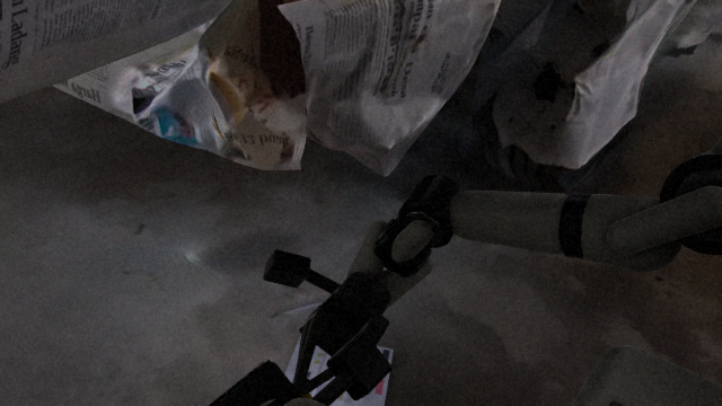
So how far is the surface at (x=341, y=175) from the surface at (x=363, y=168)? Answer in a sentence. They're about 0.06 m apart.
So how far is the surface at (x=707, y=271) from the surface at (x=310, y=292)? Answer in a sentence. They're about 0.75 m apart.
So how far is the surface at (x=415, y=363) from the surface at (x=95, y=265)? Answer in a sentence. They're about 0.54 m apart.
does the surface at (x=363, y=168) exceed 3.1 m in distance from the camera no
